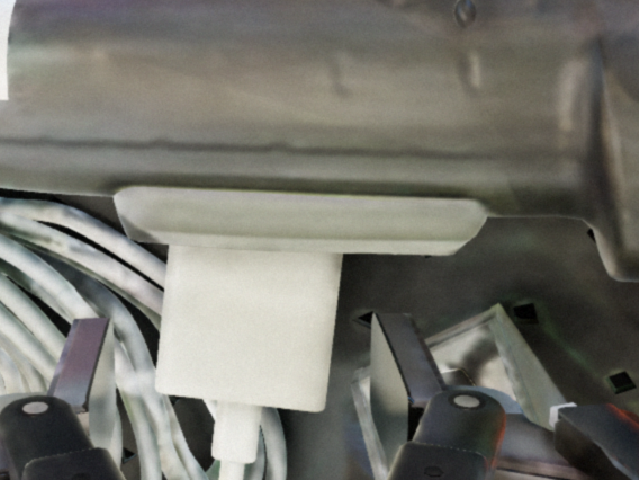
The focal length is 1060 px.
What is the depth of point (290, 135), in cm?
18.7
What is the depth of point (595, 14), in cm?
17.5
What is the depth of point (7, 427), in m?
0.158
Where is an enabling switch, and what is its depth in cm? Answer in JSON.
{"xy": [170, 92], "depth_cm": 19.0}
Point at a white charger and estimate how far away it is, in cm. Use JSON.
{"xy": [278, 307], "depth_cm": 22.2}
